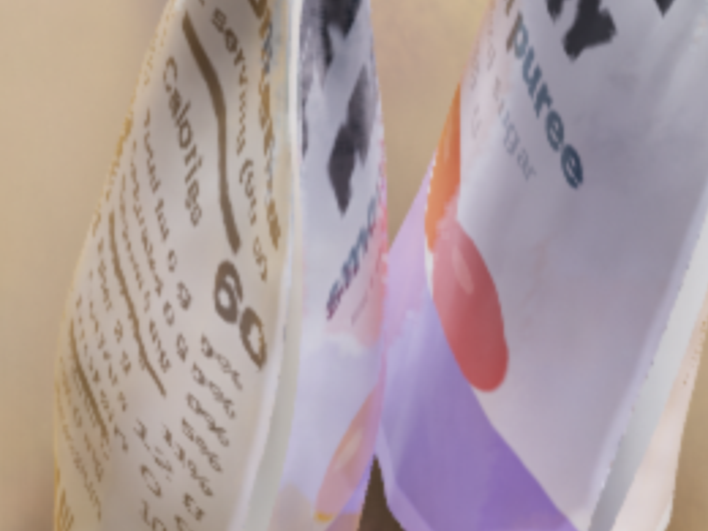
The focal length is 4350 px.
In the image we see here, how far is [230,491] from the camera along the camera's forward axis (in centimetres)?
36.6

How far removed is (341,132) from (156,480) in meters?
0.040

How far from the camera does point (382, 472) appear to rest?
16.56 inches

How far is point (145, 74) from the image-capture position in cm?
37.0

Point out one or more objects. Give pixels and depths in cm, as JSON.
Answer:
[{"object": "container", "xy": [219, 156], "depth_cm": 35.1}]

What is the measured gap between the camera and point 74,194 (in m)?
0.446

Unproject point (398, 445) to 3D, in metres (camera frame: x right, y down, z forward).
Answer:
(0.004, 0.017, 0.414)

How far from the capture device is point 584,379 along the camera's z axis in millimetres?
377

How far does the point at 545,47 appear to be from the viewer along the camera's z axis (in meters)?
0.368

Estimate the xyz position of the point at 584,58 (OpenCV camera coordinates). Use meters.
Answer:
(0.019, -0.017, 0.362)

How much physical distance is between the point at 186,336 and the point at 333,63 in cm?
2.6

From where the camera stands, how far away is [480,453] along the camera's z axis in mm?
399

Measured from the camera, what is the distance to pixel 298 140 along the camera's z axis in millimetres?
334
